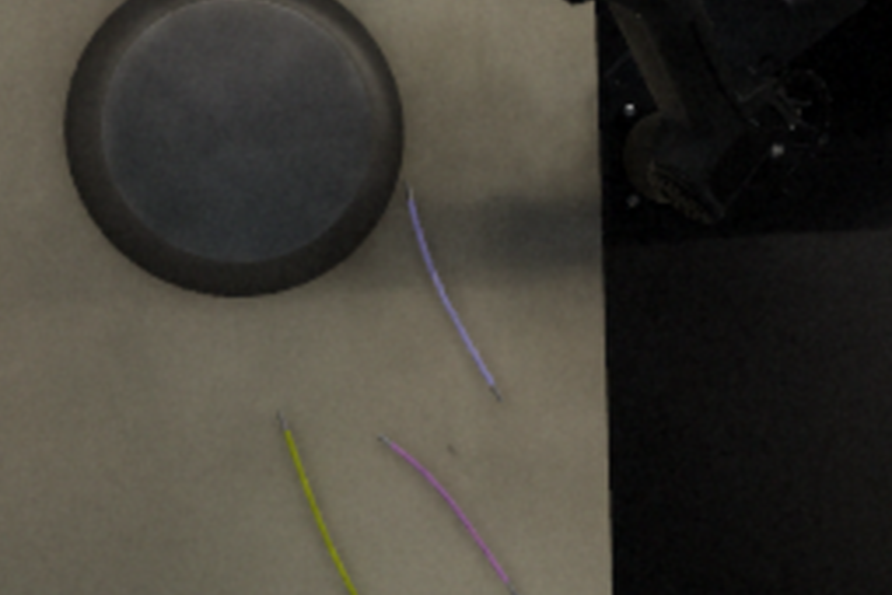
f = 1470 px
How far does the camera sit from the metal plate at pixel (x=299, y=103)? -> Depth: 112 cm.
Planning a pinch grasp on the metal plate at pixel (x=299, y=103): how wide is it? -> 25 cm, roughly.
